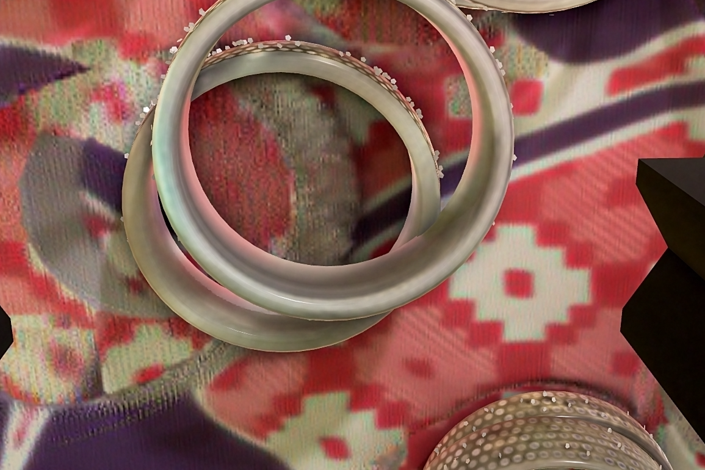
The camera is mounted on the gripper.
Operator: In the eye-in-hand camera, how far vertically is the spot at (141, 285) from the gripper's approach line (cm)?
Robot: Down: 4.4 centimeters.
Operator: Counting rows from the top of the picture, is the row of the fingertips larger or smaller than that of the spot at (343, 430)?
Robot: Smaller.
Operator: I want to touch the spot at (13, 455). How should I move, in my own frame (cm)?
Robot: Left: 7.5 centimeters, then down: 9.0 centimeters, then forward: 7.6 centimeters.
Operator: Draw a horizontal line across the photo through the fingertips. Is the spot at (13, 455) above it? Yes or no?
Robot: No.
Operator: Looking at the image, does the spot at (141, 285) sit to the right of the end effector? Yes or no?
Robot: No.
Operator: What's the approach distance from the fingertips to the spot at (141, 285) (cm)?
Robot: 7.6 centimeters.
